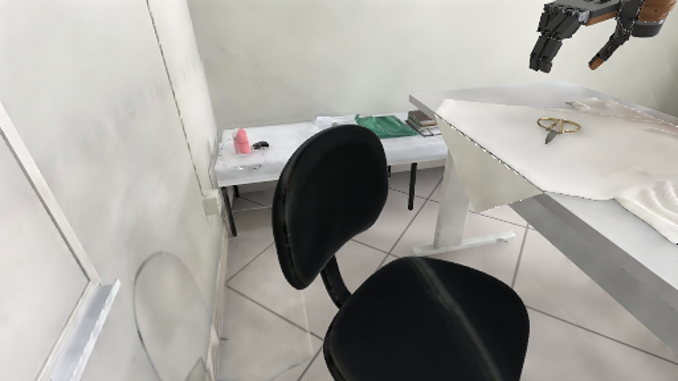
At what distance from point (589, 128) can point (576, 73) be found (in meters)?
1.577

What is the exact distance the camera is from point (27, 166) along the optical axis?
0.384 meters

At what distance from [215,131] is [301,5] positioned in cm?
74.1

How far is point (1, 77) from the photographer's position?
390 millimetres

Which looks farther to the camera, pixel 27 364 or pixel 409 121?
pixel 409 121

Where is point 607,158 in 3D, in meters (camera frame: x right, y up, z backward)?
(0.577, 0.070, -0.735)

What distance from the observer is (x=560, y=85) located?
121.5cm

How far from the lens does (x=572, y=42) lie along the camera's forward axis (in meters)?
1.984

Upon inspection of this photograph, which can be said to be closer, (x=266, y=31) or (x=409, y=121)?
(x=266, y=31)

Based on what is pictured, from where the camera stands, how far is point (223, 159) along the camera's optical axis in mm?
1511

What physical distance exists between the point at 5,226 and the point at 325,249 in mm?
462

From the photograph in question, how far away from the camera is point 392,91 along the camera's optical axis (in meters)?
1.907

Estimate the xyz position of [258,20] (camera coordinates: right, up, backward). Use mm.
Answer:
(-373, 791, -1588)

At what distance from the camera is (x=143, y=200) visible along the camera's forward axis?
29.05 inches

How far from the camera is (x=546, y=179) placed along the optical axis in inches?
26.30

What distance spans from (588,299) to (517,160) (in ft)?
3.075

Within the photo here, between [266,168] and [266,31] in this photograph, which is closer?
[266,168]

